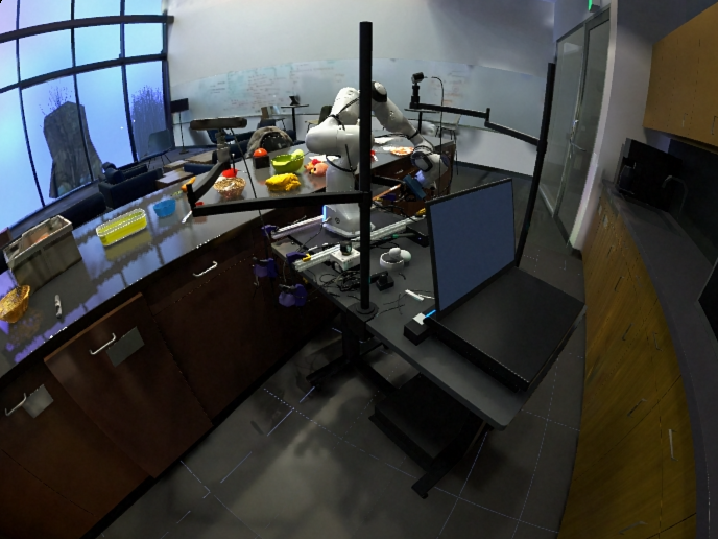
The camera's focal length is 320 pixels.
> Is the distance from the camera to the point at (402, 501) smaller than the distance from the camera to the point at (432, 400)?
Yes
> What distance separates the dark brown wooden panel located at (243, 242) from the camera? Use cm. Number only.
122.0
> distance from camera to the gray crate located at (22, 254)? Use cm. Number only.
68.9
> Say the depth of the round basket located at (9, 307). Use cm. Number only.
64.8
